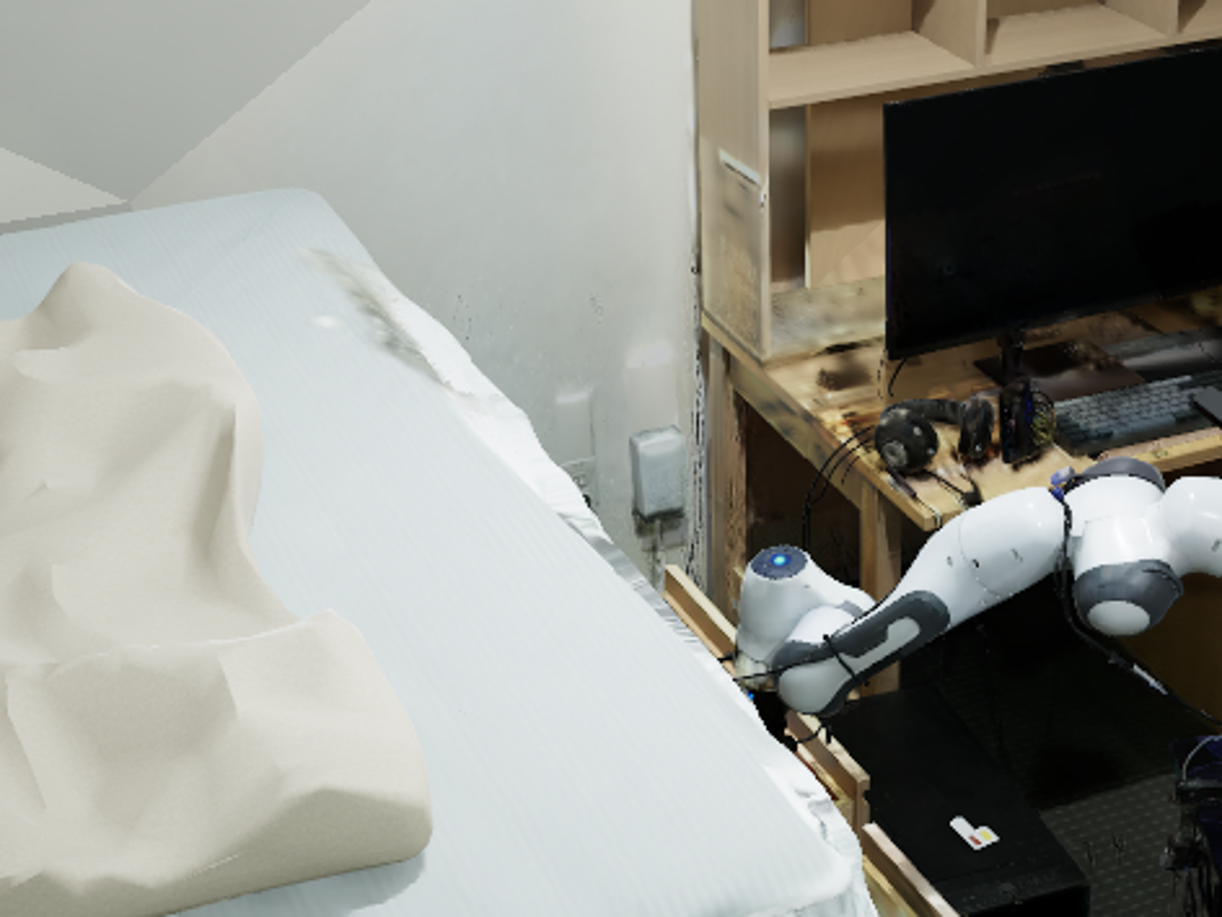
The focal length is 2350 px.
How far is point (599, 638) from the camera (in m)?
2.475
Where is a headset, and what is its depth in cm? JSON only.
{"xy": [902, 439], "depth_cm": 365.1}
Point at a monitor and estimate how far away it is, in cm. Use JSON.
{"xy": [1130, 187], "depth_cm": 392.1}
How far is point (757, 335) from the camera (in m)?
4.049
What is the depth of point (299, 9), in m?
3.766
